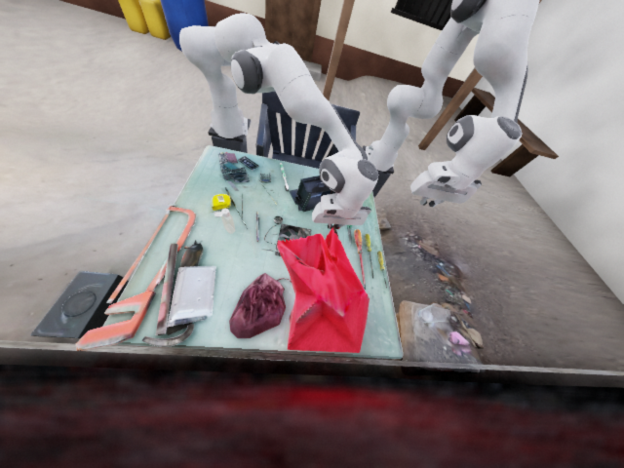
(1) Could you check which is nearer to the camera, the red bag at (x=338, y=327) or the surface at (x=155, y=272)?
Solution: red bag at (x=338, y=327)
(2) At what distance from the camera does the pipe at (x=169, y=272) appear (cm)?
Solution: 57.8
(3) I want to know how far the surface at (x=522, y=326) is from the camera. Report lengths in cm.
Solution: 137.8
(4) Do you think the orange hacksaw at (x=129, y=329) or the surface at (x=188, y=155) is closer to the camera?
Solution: orange hacksaw at (x=129, y=329)
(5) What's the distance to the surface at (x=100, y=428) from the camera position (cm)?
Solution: 19.3
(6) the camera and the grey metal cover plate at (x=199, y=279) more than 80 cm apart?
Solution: no
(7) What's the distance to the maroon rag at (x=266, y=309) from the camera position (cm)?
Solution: 57.5
